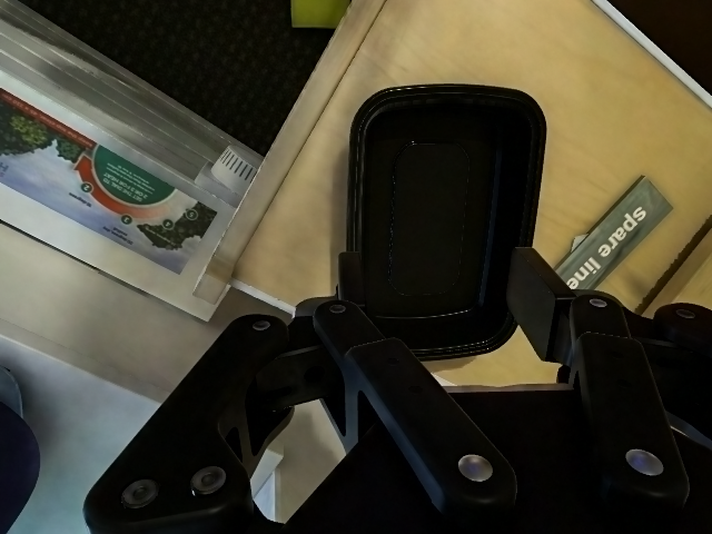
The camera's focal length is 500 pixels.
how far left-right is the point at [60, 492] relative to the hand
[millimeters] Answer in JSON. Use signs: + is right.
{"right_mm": -245}
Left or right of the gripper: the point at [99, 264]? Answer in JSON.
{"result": "left"}
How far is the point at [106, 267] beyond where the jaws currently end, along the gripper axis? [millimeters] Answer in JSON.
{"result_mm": 297}
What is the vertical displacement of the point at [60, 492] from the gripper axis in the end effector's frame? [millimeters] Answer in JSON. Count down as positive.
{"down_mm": 239}
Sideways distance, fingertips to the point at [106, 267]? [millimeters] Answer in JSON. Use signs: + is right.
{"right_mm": -263}
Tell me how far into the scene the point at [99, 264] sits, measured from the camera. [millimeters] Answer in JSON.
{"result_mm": 487}
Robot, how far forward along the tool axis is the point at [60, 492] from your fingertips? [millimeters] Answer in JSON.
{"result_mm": 121}
